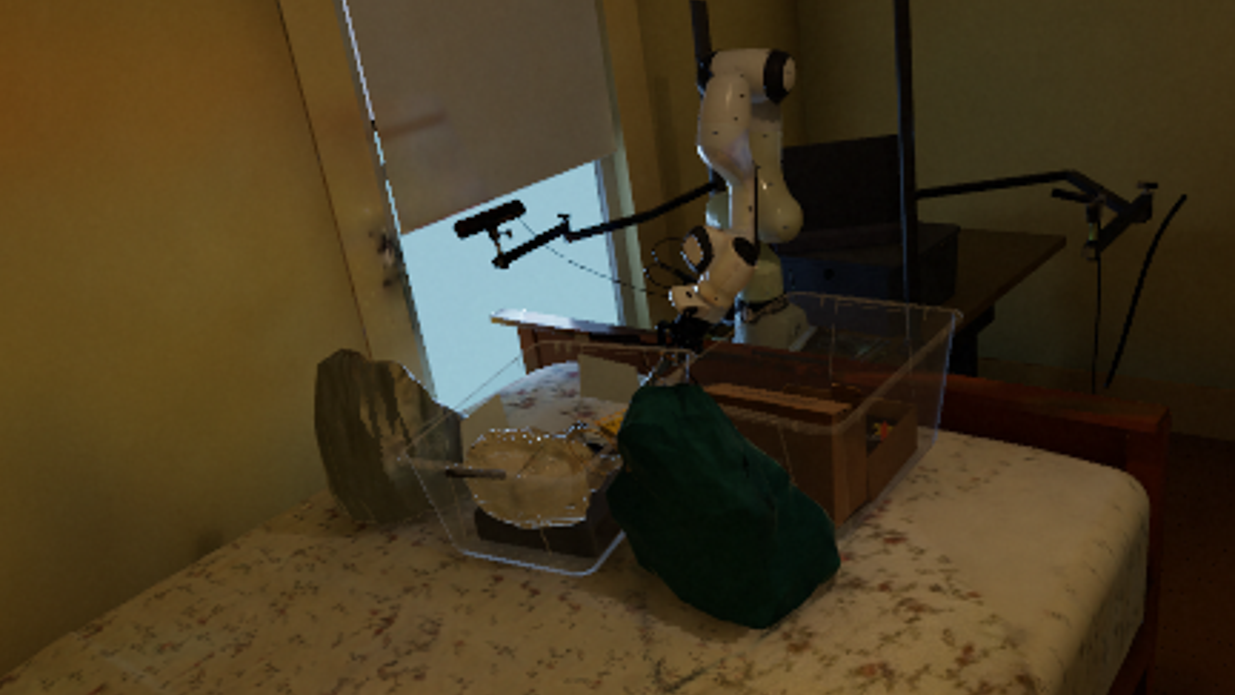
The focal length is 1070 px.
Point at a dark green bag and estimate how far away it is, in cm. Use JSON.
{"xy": [753, 524], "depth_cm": 159.4}
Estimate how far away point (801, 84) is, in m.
3.81
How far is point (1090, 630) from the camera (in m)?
1.63
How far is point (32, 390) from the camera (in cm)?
216.9
